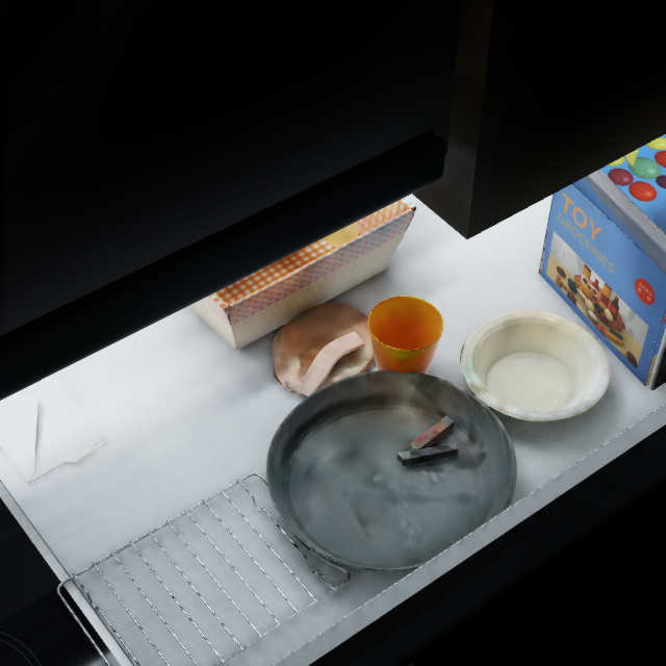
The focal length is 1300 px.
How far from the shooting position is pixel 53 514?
50.26 inches

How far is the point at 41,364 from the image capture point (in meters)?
0.661

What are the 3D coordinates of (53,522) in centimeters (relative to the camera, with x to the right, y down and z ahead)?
(-27.4, 18.6, 127.0)

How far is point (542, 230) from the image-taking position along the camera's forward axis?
1570mm

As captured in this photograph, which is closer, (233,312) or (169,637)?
(169,637)

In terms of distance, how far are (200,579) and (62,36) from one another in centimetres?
76.8

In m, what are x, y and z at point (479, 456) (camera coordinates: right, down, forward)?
(0.149, 0.126, 1.324)

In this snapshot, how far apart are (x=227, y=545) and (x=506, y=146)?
1.964ft

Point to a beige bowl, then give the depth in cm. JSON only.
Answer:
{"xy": [509, 363], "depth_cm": 141.8}

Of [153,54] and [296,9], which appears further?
[296,9]

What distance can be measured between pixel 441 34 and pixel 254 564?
2.208ft

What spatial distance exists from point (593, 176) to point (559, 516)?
1.187 ft

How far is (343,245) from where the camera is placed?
140.2 centimetres

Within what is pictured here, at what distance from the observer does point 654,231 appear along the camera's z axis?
1.271 meters

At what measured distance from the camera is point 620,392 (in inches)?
54.82

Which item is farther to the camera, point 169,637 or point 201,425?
point 201,425

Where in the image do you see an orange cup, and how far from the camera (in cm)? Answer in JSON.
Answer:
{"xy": [412, 329], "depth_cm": 140.1}

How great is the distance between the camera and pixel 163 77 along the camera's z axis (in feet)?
1.957

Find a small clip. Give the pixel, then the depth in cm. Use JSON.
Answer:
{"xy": [417, 446], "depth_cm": 132.2}

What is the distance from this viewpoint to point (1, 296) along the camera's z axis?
615mm
